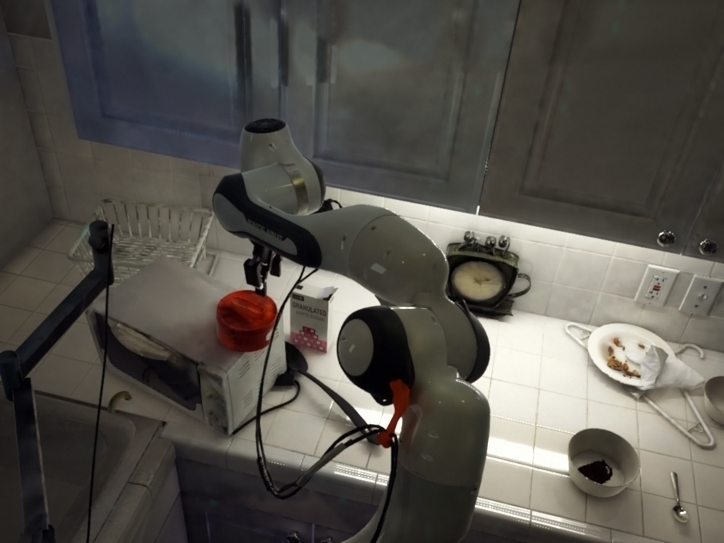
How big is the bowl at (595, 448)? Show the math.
Real size ≈ 14.5 cm
Edges: (573, 434), (626, 487)
Size in pixels = √((626 - 573)² + (487 - 434)²) = 75 px
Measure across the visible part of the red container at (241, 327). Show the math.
Real size ≈ 13.3 cm
Edges: (235, 351), (253, 290)
Size in pixels = √((253 - 235)² + (351 - 290)²) = 64 px
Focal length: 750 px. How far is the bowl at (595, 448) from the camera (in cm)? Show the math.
Depth = focal length · real size / size in pixels = 750 · 14.5 / 75 = 145.0 cm
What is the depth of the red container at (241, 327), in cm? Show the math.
Depth = focal length · real size / size in pixels = 750 · 13.3 / 64 = 155.9 cm
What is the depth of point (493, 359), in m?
1.799
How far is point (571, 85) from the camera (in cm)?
122.1
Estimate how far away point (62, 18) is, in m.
1.367
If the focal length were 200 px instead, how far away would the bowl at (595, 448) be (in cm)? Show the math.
Depth = focal length · real size / size in pixels = 200 · 14.5 / 75 = 38.7 cm
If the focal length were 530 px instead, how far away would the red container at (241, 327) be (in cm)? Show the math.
Depth = focal length · real size / size in pixels = 530 · 13.3 / 64 = 110.1 cm
